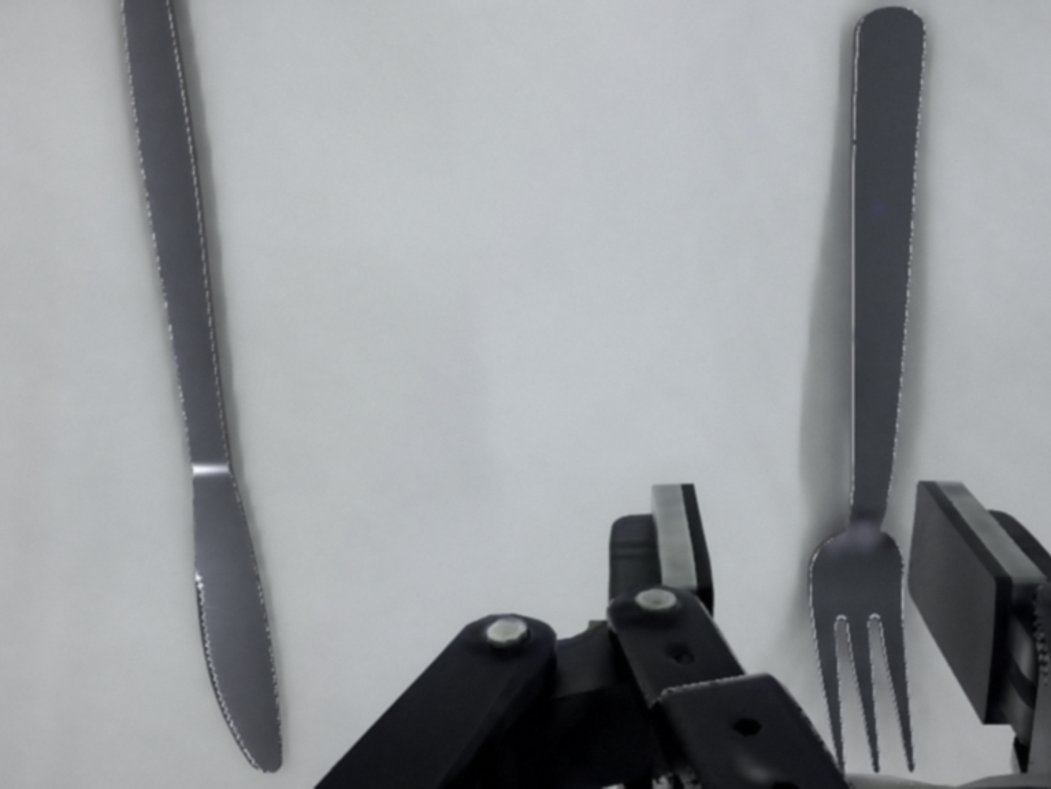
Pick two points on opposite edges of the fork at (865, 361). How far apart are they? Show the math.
Physical size ~ 17.4 cm
Edge pixels: (861, 709), (871, 11)
Apparent size = sqrt((871 - 861)**2 + (709 - 11)**2) = 698 px
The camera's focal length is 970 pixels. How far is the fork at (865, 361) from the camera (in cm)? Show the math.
Depth = focal length * physical size / apparent size = 970 * 17.4 / 698 = 24.2 cm
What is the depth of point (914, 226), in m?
0.237
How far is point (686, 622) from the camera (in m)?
0.114
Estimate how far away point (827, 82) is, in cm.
22.7
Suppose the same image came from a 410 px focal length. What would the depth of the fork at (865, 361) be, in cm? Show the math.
Depth = focal length * physical size / apparent size = 410 * 17.4 / 698 = 10.2 cm
